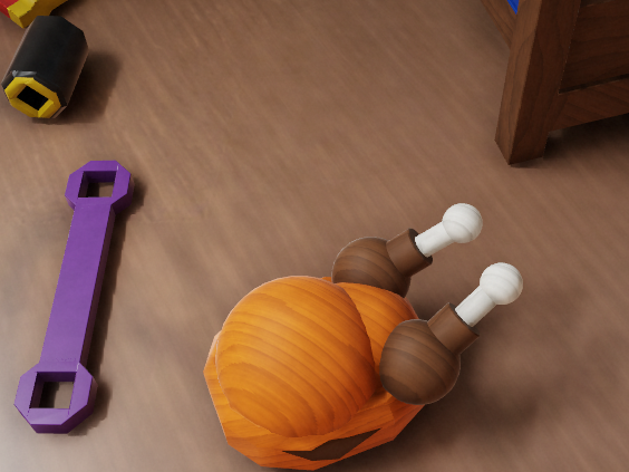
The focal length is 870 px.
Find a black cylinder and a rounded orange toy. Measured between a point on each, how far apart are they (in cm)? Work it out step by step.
Black cylinder: pixel (60, 58), depth: about 30.5 cm
Rounded orange toy: pixel (316, 366), depth: about 20.1 cm
Gap across the image: about 12.7 cm
Depth gap = 30.5 - 20.1 = 10.4 cm
Total distance = sqrt(gap across the image^2 + depth gap^2) = sqrt(12.7^2 + 10.4^2) = 16.4 cm
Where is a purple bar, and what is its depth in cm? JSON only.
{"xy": [65, 366], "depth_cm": 24.6}
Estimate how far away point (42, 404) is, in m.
0.247
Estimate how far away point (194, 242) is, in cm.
27.6
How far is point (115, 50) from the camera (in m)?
0.333
